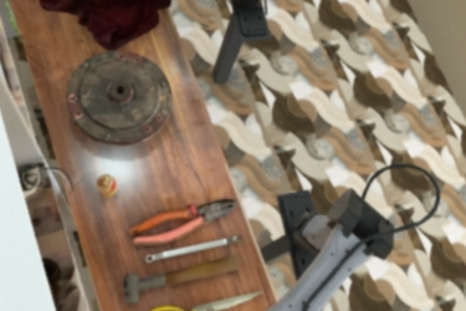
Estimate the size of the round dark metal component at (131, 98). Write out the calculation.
Physical size: about 21.1 cm
Opposite edges: (66, 98), (171, 98)
Size in the image = 171 - 66 = 105 px
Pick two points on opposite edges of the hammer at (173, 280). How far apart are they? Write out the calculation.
Physical size: about 22.9 cm
Opposite edges: (124, 289), (237, 269)
Size in the image = sqrt((237 - 124)^2 + (289 - 269)^2) = 115 px
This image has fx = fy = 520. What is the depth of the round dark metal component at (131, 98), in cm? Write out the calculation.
Distance = focal length * physical size / size in the image = 520 * 21.1 / 105 = 104.5 cm
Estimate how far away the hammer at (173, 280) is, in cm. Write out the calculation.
Distance = focal length * physical size / size in the image = 520 * 22.9 / 115 = 103.5 cm
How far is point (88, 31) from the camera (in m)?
1.216
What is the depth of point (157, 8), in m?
1.282
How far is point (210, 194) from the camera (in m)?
1.175
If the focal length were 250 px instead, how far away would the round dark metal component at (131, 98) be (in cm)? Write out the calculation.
Distance = focal length * physical size / size in the image = 250 * 21.1 / 105 = 50.2 cm
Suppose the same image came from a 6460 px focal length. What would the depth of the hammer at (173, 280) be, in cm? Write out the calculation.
Distance = focal length * physical size / size in the image = 6460 * 22.9 / 115 = 1286.4 cm
